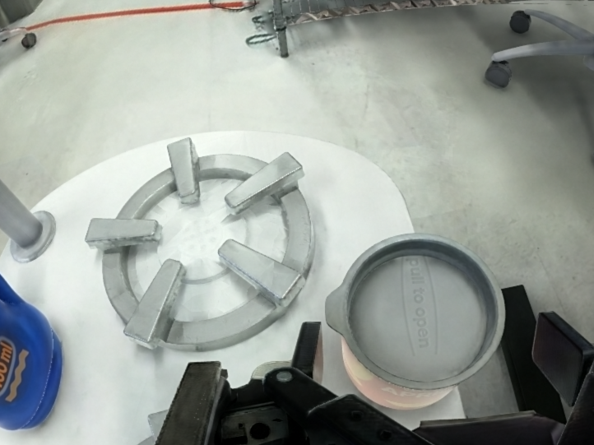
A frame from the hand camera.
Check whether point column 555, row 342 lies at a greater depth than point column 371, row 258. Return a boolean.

false

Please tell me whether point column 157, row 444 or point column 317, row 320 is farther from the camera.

point column 317, row 320

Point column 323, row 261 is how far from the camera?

23.0 cm

